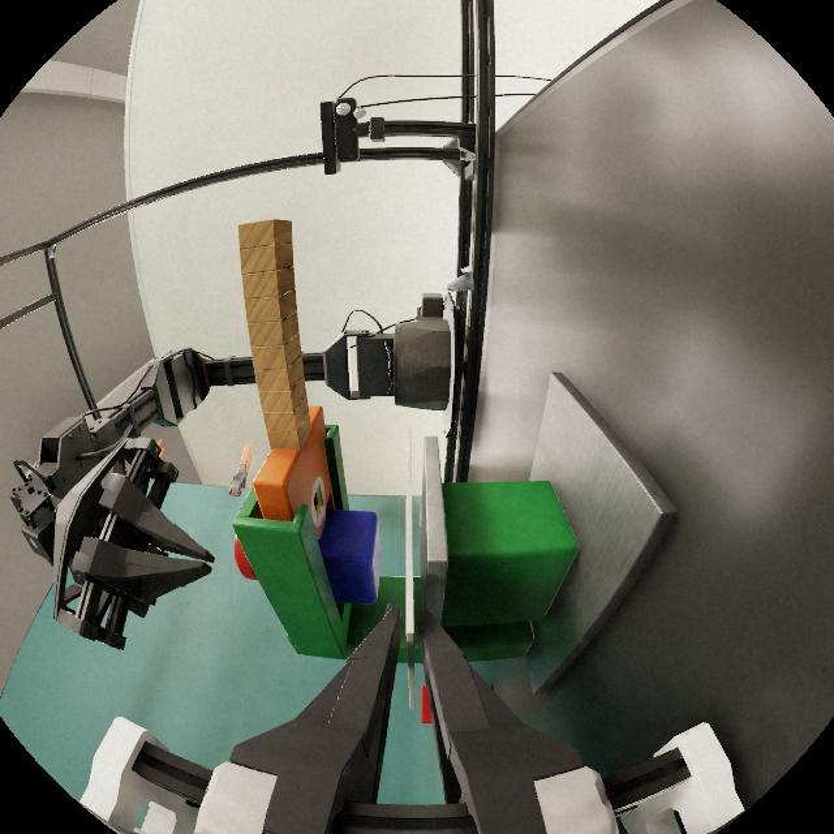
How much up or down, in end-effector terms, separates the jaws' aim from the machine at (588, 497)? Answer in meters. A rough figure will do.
Up 0.03 meters
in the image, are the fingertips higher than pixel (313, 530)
No
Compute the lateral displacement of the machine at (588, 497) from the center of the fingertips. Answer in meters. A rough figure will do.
Right 0.08 meters
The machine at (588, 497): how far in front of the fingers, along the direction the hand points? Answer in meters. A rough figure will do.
0.04 meters
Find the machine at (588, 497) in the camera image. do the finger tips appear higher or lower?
Lower
